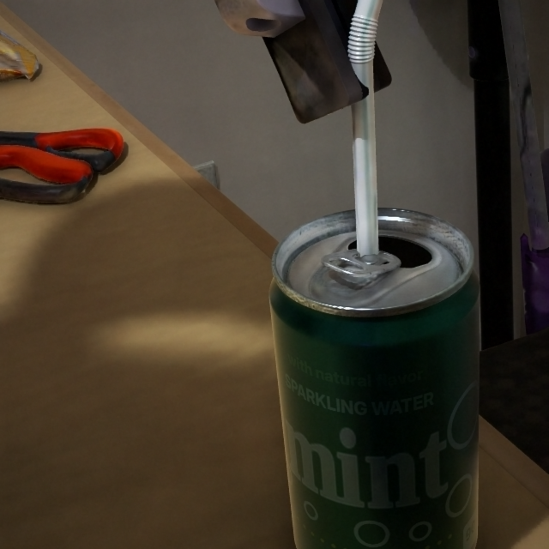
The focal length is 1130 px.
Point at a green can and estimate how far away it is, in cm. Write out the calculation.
Position in the image: (379, 324)
Endpoints: (277, 378), (479, 378)
Span in the image = 479 - 277 = 202 px
Physical span ≈ 5.5 cm
Depth = focal length × physical span / span in the image = 1130 × 5.5 / 202 = 30.8 cm
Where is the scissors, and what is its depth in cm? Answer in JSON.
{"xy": [35, 151], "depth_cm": 61.9}
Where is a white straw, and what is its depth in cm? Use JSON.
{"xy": [360, 32], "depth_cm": 27.3}
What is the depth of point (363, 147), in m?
0.288
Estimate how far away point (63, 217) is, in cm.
57.0
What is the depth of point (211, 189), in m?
0.582
